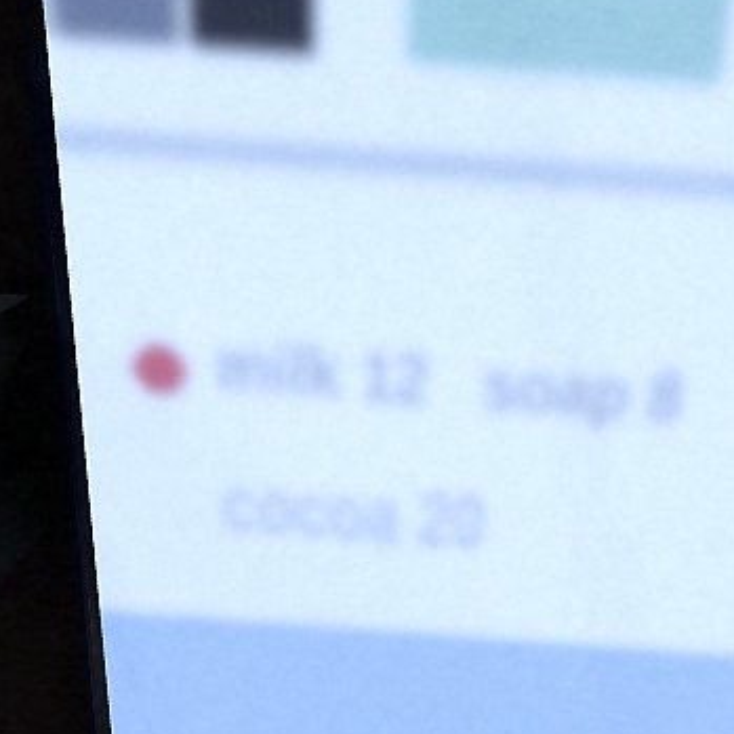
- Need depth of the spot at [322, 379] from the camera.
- 94 mm
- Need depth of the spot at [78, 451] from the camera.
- 99 mm
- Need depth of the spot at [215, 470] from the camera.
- 98 mm
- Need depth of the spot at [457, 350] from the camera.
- 91 mm
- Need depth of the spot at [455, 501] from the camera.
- 96 mm
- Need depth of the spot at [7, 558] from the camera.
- 95 mm
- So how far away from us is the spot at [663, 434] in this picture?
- 91 mm
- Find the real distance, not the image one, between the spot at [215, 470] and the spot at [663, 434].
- 39 mm
